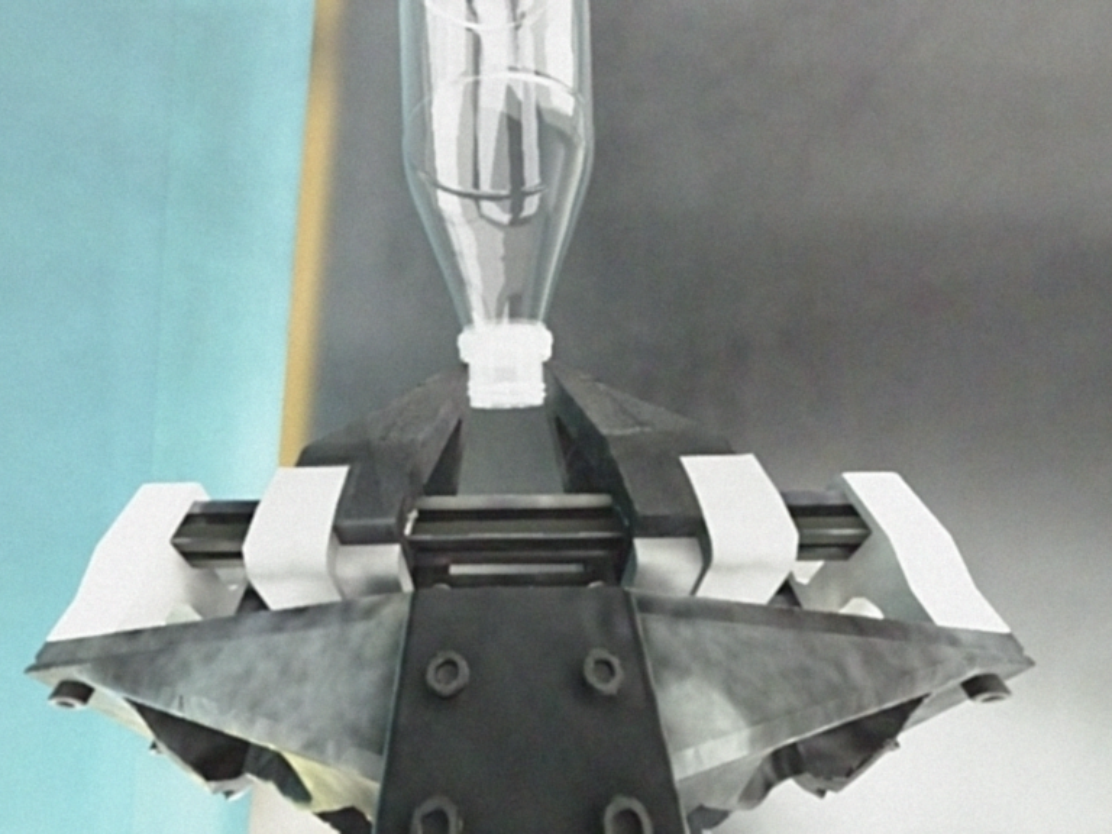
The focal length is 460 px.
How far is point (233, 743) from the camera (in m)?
0.074
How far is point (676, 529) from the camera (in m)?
0.077
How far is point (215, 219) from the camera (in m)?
0.250
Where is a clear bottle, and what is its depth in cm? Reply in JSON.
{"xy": [510, 144], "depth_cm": 12.9}
